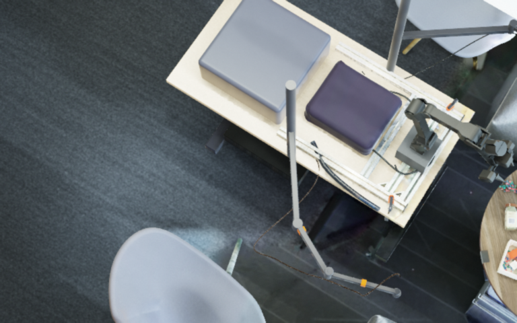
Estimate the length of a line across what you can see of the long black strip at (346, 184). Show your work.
Actual span ≈ 32.8 cm
Endpoints: (318, 158), (375, 210)
Span in pixels = √((375 − 318)² + (210 − 158)²) = 77 px
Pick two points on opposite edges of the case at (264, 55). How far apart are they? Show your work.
Actual span ≈ 44.6 cm
Endpoints: (236, 100), (292, 12)
Span in pixels = √((292 − 236)² + (100 − 12)²) = 104 px
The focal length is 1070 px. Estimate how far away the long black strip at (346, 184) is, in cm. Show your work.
Distance from the camera = focal length × actual span / span in pixels = 1070 × 32.8 / 77 = 455.8 cm
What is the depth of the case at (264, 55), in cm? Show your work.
Distance from the camera = focal length × actual span / span in pixels = 1070 × 44.6 / 104 = 458.9 cm
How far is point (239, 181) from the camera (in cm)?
553.3
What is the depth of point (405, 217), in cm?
452.3
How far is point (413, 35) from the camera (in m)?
4.319
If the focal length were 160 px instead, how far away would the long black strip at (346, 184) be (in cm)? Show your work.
Distance from the camera = focal length × actual span / span in pixels = 160 × 32.8 / 77 = 68.2 cm
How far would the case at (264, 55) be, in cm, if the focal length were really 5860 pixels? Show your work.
Distance from the camera = focal length × actual span / span in pixels = 5860 × 44.6 / 104 = 2513.0 cm
